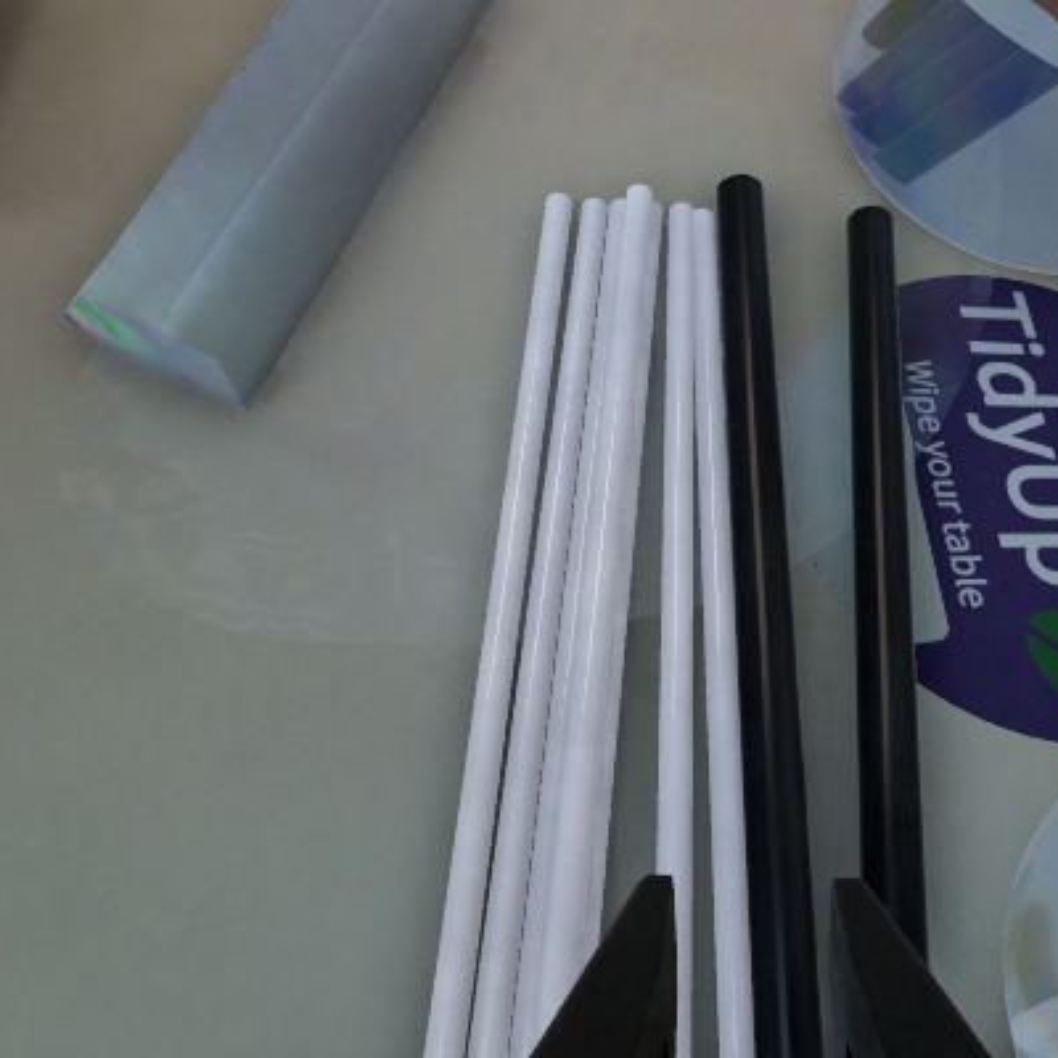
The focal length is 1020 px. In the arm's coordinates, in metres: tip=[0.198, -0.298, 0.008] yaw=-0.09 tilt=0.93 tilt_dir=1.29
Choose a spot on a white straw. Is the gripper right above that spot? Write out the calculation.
White straw: pixel (567, 855)
Going straight down, the gripper lands at: (639, 965)
Gap right in the picture: about -0.013 m
Gap up in the picture: about 0.016 m
Picture right, in the arm's axes = (cos(yaw), sin(yaw)) = (cos(-0.09), sin(-0.09)) = (0.996, -0.090)
Picture up, in the arm's axes = (-sin(yaw), cos(yaw)) = (0.090, 0.996)
Move = gap right * picture right + gap up * picture up = -0.013 * (0.996, -0.090) + 0.016 * (0.090, 0.996) = (-0.012, 0.017) m
New position = tip + move = (0.198, -0.298) + (-0.012, 0.017) = (0.186, -0.281) m
Length of the move = sqrt((-0.012)^2 + 0.017^2) = 0.021 m
Lined up (within 0.02 m)? 0.021 >= 0.02, so no
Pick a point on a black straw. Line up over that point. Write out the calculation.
Black straw: pixel (892, 599)
Going straight down, the gripper lands at: (639, 965)
Gap right in the picture: about 0.046 m
Gap up in the picture: about 0.065 m
Picture right, in the arm's axes = (cos(yaw), sin(yaw)) = (cos(-0.09), sin(-0.09)) = (0.996, -0.090)
Picture up, in the arm's axes = (-sin(yaw), cos(yaw)) = (0.090, 0.996)
Move = gap right * picture right + gap up * picture up = 0.046 * (0.996, -0.090) + 0.065 * (0.090, 0.996) = (0.052, 0.061) m
New position = tip + move = (0.198, -0.298) + (0.052, 0.061) = (0.250, -0.237) m
Length of the move = sqrt(0.052^2 + 0.061^2) = 0.080 m
Already lined up (within 0.02 m)? 0.080 >= 0.02, so no
